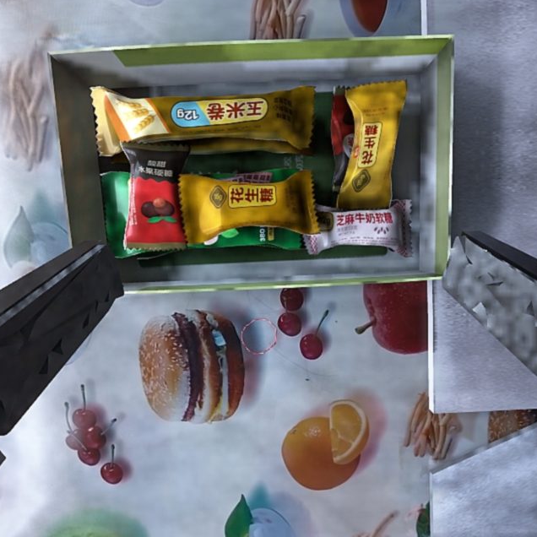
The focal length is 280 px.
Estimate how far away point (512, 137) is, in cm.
20.9
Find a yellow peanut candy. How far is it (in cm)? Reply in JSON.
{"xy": [370, 181], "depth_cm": 19.1}
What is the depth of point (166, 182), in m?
0.17
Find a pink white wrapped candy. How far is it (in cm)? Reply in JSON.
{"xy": [335, 231], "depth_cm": 18.2}
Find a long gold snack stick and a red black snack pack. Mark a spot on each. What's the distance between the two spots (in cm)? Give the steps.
Long gold snack stick: pixel (179, 113), depth ≈ 16.7 cm
Red black snack pack: pixel (156, 230), depth ≈ 17.7 cm
Offset in the image plane ≈ 7.1 cm
Depth offset = 17.7 - 16.7 = 1.0 cm
Distance = sqrt(offset in the image plane^2 + depth offset^2) = sqrt(7.1^2 + 1.0^2) = 7.2 cm
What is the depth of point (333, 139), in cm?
20.4
